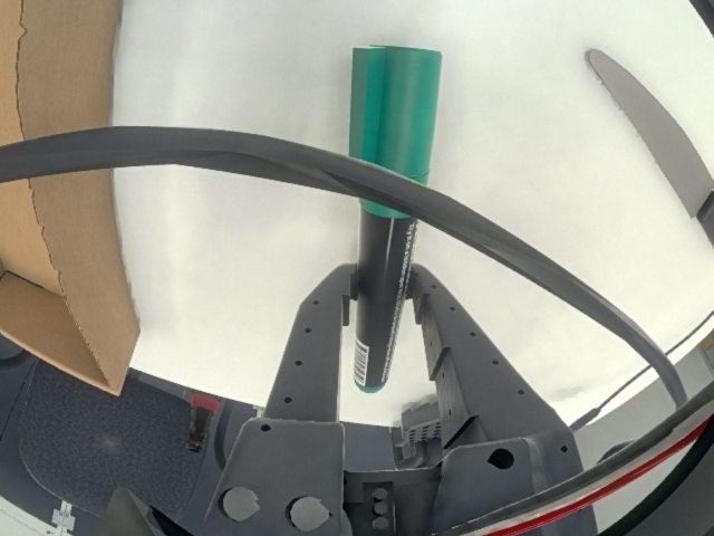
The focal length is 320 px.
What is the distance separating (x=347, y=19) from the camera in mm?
68

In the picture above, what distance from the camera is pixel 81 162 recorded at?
0.026 metres

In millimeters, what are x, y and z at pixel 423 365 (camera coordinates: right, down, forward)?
(40, 59, 182)

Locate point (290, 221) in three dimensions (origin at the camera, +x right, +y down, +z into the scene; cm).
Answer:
(-2.4, -1.7, 11.2)

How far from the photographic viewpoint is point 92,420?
1.518 feet

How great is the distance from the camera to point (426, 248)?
122mm

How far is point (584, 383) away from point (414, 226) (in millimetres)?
281

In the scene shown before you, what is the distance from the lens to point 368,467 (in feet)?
4.677

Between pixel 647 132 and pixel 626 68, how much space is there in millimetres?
29

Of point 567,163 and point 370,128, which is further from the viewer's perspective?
point 567,163

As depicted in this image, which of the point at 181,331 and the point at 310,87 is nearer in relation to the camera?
the point at 310,87

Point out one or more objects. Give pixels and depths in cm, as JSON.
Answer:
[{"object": "bottle", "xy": [196, 437], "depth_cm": 34.7}, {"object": "knife", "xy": [681, 159], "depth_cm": 8.4}, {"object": "marker", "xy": [380, 321], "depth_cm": 10.2}]

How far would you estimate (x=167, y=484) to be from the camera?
19.26 inches

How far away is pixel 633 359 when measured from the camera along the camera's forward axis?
0.707 ft

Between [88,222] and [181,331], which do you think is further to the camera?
[181,331]

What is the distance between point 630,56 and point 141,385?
2.928 feet

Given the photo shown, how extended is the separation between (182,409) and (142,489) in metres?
0.228

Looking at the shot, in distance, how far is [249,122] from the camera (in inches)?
3.42
